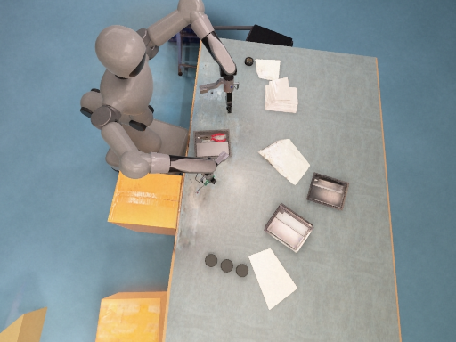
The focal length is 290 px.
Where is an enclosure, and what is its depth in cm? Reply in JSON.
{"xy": [333, 191], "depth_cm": 171.6}
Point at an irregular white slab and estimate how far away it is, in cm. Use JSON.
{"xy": [297, 166], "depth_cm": 176.2}
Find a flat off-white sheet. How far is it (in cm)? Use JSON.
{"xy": [265, 67], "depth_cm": 193.8}
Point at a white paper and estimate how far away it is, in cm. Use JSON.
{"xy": [272, 279], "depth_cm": 158.3}
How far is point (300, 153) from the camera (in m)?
1.802
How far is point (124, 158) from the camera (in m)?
1.198
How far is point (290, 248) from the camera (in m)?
1.603
